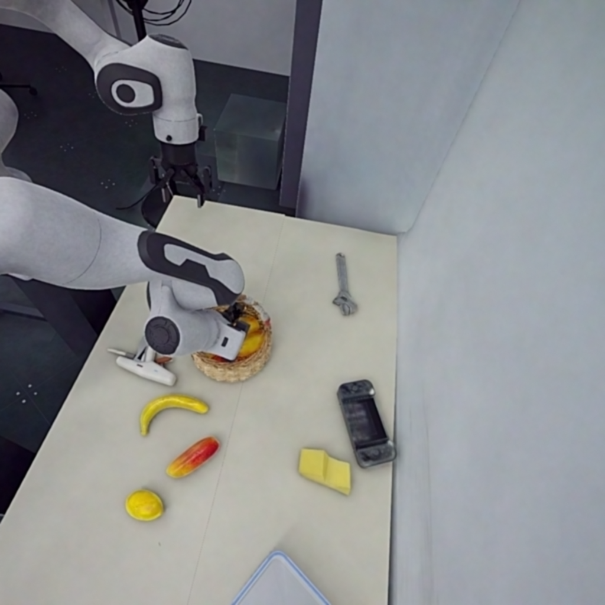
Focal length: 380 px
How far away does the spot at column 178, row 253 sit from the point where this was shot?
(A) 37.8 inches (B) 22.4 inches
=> B
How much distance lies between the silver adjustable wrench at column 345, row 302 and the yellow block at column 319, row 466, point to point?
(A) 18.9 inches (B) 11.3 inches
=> A
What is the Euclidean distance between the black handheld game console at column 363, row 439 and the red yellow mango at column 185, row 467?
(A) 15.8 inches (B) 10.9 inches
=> A
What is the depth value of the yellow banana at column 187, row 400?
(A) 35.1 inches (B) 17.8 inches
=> A
